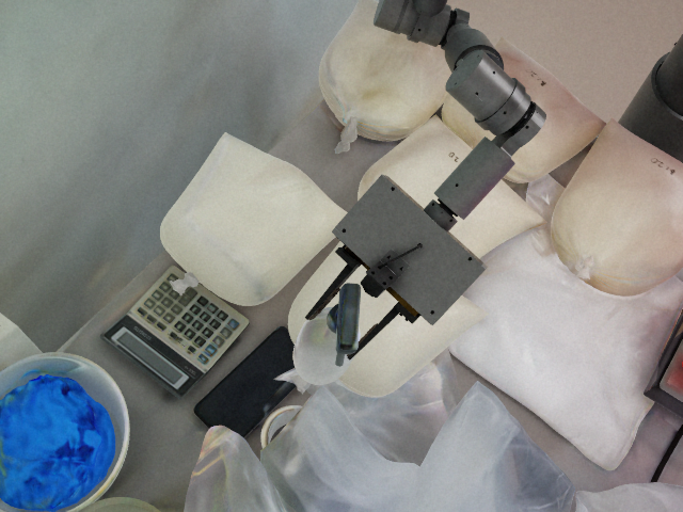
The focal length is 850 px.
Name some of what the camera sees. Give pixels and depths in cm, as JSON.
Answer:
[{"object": "calculator", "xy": [185, 340], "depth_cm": 123.0}, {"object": "white filled bag", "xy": [217, 221], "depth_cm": 117.2}, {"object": "crumpled blue material", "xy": [45, 462], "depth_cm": 106.1}]

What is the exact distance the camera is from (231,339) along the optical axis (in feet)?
4.056

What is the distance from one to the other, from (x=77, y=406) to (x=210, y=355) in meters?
0.205

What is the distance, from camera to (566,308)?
128.4 centimetres

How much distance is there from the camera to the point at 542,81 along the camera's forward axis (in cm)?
131.9

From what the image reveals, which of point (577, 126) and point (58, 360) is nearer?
point (58, 360)

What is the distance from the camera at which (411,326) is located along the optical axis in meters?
1.152

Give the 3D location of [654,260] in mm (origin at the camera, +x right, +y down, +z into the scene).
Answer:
(456, 7, 1237)

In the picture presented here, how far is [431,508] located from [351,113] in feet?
2.092

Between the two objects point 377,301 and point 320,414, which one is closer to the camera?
point 320,414

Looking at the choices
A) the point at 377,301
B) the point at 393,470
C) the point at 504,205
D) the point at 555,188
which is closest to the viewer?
the point at 393,470

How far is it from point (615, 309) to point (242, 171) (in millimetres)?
598

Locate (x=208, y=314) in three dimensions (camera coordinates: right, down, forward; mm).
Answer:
(-196, 86, 1251)

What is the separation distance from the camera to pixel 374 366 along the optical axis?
113.1cm

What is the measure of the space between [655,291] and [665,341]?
80mm

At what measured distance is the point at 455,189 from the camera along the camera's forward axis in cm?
88.5

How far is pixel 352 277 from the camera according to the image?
3.829 ft

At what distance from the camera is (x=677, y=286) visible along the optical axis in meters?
1.308
